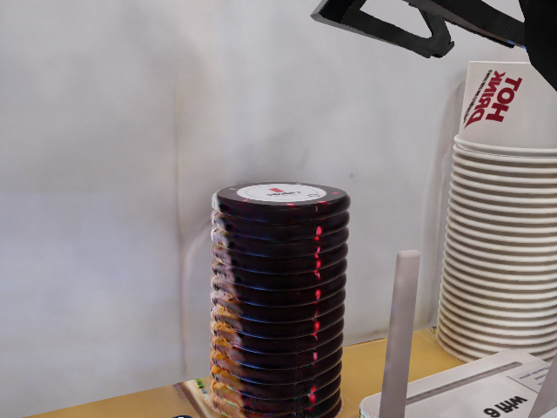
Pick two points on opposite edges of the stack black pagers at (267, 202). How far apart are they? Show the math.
True size ≈ 10.7 cm
Opposite edges: (211, 202), (350, 202)
Apparent size = 350 - 211 = 139 px
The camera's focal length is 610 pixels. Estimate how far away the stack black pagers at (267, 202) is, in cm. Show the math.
Depth = focal length · true size / apparent size = 610 · 10.7 / 139 = 47.0 cm
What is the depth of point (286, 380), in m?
0.471
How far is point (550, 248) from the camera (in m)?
0.555
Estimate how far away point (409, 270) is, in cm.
36.5
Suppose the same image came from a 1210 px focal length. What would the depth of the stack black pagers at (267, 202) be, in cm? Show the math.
Depth = focal length · true size / apparent size = 1210 · 10.7 / 139 = 93.1 cm
